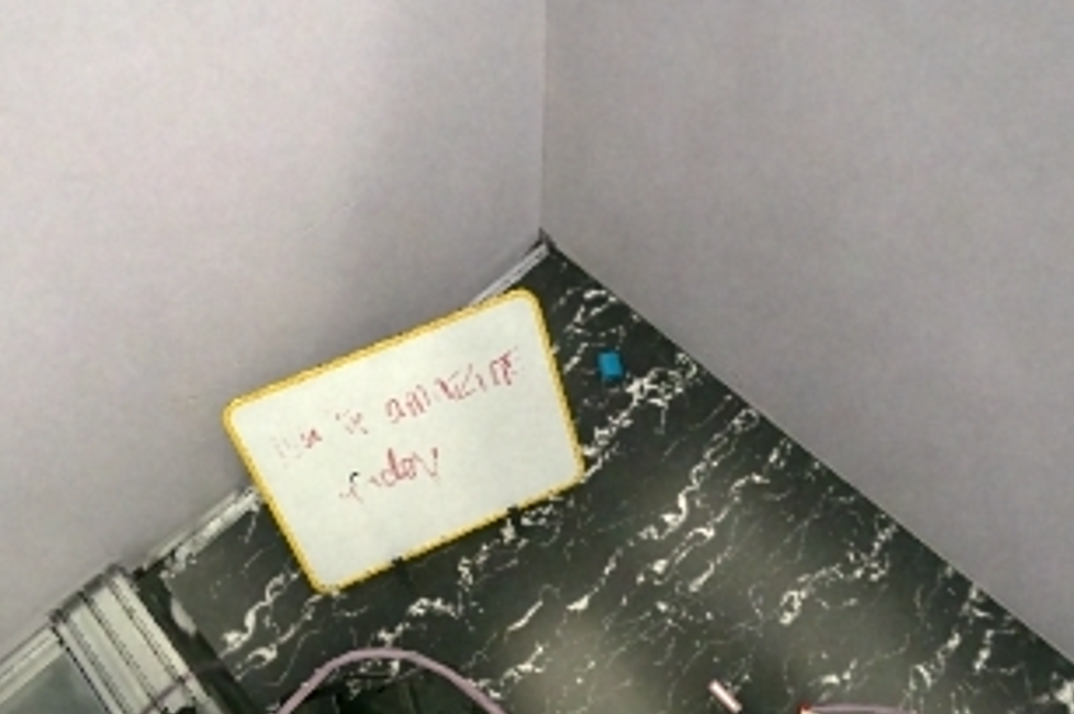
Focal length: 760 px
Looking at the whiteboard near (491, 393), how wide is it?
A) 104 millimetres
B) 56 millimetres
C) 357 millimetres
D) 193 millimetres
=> C
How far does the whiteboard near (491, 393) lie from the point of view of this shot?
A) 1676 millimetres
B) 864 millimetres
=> B
